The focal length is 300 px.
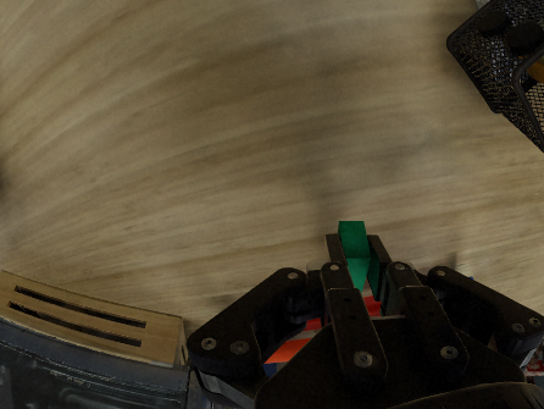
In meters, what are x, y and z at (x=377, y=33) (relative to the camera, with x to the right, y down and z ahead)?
(0.052, -0.092, 0.134)

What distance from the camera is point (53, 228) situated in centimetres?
24.8

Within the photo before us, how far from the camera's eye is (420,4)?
0.391 feet

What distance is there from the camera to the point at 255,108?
16.9 centimetres

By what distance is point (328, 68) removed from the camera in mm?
151

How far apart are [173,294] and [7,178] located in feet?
0.708

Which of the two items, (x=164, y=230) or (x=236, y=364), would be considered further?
(x=164, y=230)

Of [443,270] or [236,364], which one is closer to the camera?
[236,364]

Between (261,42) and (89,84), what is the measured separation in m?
0.111

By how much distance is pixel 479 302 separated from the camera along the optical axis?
0.091 metres

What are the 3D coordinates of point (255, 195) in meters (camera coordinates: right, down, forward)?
(-0.012, -0.006, 0.213)

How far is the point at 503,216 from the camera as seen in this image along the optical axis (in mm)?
208

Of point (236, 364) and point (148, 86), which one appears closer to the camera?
point (236, 364)

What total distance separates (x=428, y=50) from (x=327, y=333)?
6.00 inches

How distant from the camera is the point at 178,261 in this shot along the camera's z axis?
0.881 ft

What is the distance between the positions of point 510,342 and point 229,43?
18.3 cm

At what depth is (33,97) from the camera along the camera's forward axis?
6.27 inches
